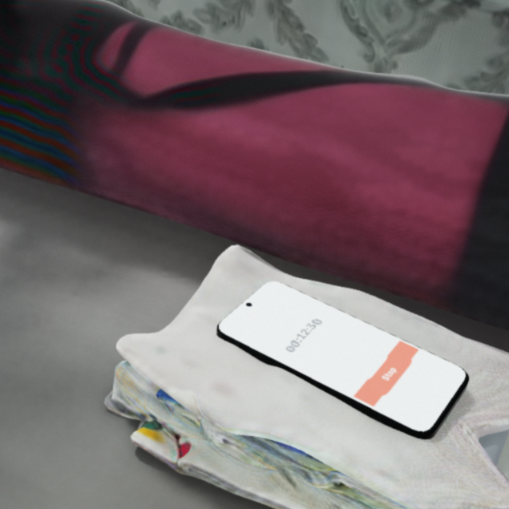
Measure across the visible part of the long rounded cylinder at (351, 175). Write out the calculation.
Real size ≈ 16.6 cm
Edges: (322, 272), (383, 73)
Size in the image = √((383 - 322)² + (272 - 73)²) = 208 px
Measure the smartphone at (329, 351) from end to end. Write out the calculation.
Real size ≈ 15.9 cm
Edges: (236, 307), (452, 409)
Size in the image = √((452 - 236)² + (409 - 307)²) = 239 px
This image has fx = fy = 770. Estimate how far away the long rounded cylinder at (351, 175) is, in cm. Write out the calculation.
Depth = focal length · real size / size in the image = 770 · 16.6 / 208 = 61.5 cm
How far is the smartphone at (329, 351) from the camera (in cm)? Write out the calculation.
Depth = focal length · real size / size in the image = 770 · 15.9 / 239 = 51.2 cm
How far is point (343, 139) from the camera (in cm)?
57.0
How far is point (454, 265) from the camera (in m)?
0.577
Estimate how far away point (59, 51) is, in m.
0.626
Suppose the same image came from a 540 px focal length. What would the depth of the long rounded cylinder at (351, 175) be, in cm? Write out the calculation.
Depth = focal length · real size / size in the image = 540 · 16.6 / 208 = 43.1 cm
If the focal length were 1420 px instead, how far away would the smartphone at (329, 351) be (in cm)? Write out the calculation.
Depth = focal length · real size / size in the image = 1420 · 15.9 / 239 = 94.5 cm
